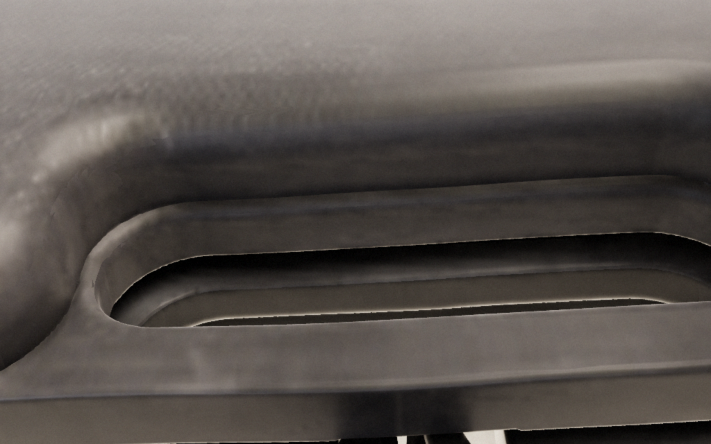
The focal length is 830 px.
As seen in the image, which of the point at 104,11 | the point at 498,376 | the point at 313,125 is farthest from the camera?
the point at 104,11

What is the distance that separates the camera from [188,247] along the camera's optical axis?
0.431 ft

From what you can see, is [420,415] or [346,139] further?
[346,139]

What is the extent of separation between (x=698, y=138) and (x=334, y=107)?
54 mm

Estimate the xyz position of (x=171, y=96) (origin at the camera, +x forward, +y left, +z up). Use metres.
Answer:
(0.123, 0.027, 0.019)

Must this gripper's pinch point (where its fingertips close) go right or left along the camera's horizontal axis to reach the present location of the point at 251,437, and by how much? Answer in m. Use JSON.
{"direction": "left", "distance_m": 0.019}

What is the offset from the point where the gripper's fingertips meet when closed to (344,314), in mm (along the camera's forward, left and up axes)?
(22, 9, 20)

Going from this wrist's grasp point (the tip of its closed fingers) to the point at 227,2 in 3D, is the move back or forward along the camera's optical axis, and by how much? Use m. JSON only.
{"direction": "forward", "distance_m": 0.027}

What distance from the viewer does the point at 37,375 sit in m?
0.10

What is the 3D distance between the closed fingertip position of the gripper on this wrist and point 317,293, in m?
0.03

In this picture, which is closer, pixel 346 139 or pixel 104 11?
pixel 346 139

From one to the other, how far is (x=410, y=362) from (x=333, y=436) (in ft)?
0.04

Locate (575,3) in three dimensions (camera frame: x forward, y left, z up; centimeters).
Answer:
(14.0, -3.7, 3.7)

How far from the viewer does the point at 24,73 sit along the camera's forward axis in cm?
12.8

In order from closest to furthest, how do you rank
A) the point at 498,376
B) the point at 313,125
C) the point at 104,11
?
1. the point at 498,376
2. the point at 313,125
3. the point at 104,11

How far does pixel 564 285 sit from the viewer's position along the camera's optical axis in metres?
0.14

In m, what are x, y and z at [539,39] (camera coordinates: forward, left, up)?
(0.129, -0.029, 0.028)

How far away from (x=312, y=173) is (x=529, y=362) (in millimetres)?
45

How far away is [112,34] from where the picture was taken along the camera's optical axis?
13.9 centimetres

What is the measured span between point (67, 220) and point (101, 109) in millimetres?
19

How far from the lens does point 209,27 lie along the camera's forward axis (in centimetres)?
13.9

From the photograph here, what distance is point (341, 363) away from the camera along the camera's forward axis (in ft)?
0.33

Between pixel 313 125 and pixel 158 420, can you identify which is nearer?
pixel 158 420

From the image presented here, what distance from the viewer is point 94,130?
4.67 inches

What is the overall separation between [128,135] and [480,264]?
0.06 m

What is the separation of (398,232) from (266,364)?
39mm

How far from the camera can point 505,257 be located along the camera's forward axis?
0.450 ft
